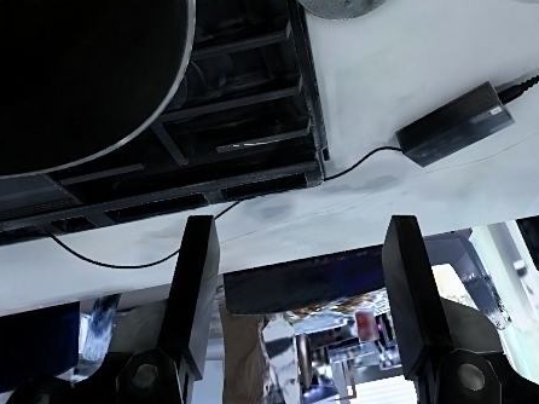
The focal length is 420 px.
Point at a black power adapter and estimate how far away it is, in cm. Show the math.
Position in the image: (439, 127)
Endpoints: (402, 151), (501, 102)
Apparent size = sqrt((501 - 402)^2 + (151 - 102)^2) = 110 px
True size ≈ 10.9 cm
Distance from the camera = focal length * true size / apparent size = 420 * 10.9 / 110 = 41.6 cm
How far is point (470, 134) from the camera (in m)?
0.450
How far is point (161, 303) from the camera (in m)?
0.103
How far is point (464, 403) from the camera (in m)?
0.082
